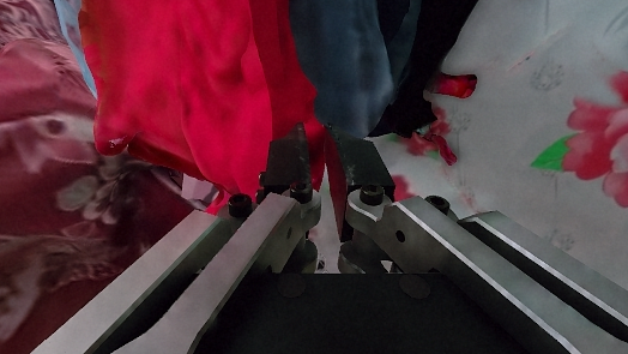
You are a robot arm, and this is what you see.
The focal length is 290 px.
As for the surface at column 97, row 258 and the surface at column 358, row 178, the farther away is the surface at column 97, row 258.
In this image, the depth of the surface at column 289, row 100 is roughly 0.126 m.
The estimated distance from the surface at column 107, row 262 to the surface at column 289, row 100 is 0.424 m.
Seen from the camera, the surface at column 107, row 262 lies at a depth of 0.395 m.
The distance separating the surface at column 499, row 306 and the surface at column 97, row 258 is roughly 0.491 m.
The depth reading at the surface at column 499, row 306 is 0.041 m.
